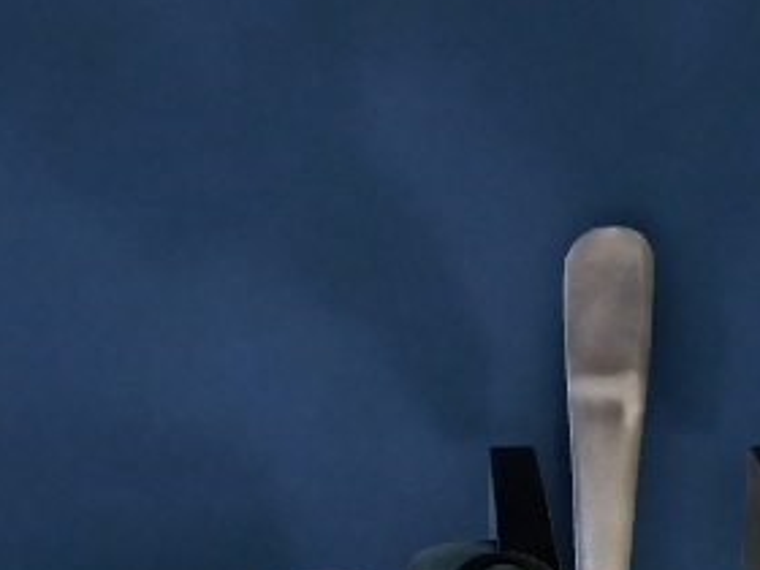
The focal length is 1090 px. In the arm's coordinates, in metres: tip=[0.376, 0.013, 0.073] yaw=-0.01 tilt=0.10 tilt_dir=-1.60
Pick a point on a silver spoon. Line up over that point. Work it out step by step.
Silver spoon: at (606, 408)
Spot straight below the gripper: (629, 471)
Error right in the picture ~ -0.004 m
Error up in the picture ~ 0.011 m
Picture right, in the arm's axes = (cos(yaw), sin(yaw)) = (cos(-0.01), sin(-0.01)) = (1.000, -0.010)
Picture up, in the arm's axes = (-sin(yaw), cos(yaw)) = (0.010, 1.000)
Move = error right * picture right + error up * picture up = -0.004 * (1.000, -0.010) + 0.011 * (0.010, 1.000) = (-0.004, 0.011) m
Target = tip + move = (0.376, 0.013) + (-0.004, 0.011) = (0.372, 0.024) m
Length of the move = sqrt((-0.004)**2 + 0.011**2) = 0.012 m
Lined up to begin with (within 0.02 m)? 0.012 < 0.02, so yes
